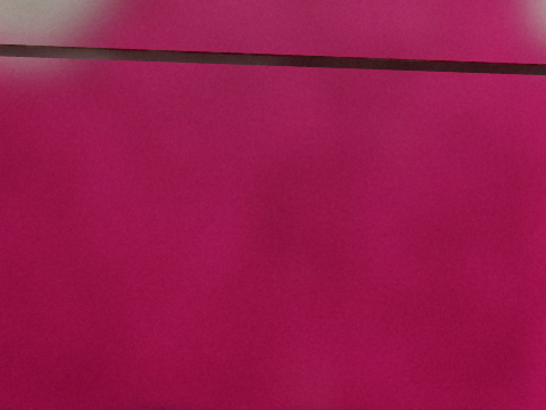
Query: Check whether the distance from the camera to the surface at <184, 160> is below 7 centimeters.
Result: yes
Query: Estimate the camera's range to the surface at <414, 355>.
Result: 3 centimeters
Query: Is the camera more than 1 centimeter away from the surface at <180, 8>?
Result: yes
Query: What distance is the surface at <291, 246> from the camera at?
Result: 3 centimeters
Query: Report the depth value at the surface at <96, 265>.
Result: 3 centimeters
